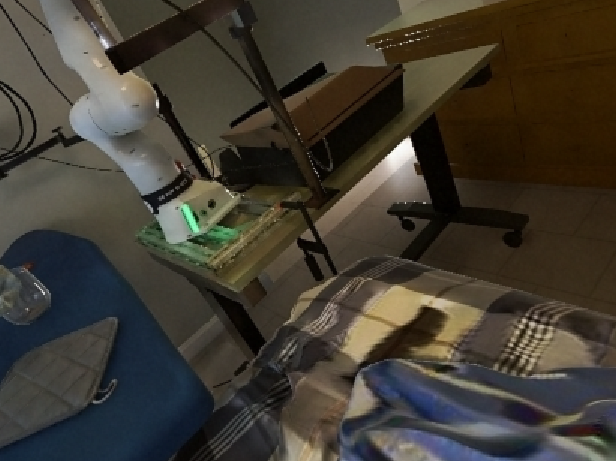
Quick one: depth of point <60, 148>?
Close to 1.5 m.
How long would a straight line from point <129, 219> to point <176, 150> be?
It's about 0.4 m.
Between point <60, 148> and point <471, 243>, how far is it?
Best guess: 1.7 m.
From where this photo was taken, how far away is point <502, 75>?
I'd say 1.8 m.
